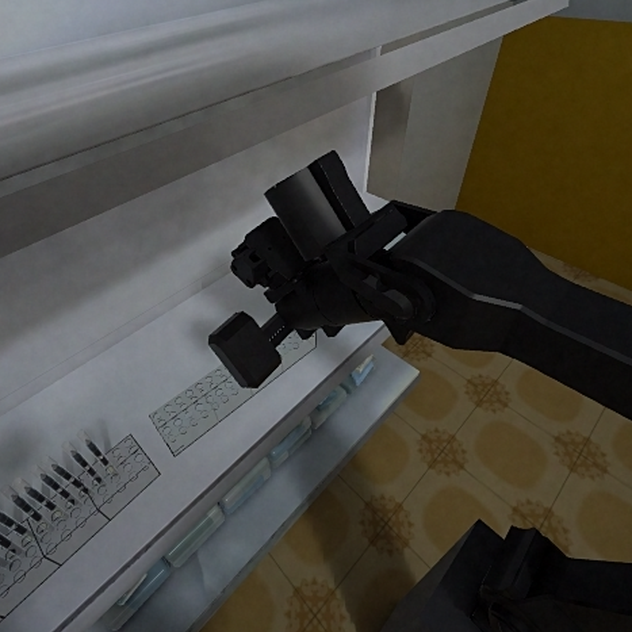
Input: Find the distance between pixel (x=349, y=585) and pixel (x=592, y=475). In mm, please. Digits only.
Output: 817
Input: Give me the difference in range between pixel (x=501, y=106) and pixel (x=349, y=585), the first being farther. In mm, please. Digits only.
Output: 592
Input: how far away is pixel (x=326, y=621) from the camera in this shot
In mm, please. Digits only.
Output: 1089
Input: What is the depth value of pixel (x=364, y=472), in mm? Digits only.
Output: 1324
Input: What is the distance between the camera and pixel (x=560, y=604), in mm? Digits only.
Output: 351
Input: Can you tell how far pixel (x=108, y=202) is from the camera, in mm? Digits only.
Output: 217
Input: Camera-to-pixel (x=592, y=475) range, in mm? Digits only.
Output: 1342
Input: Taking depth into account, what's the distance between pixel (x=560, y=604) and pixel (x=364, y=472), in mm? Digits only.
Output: 1010
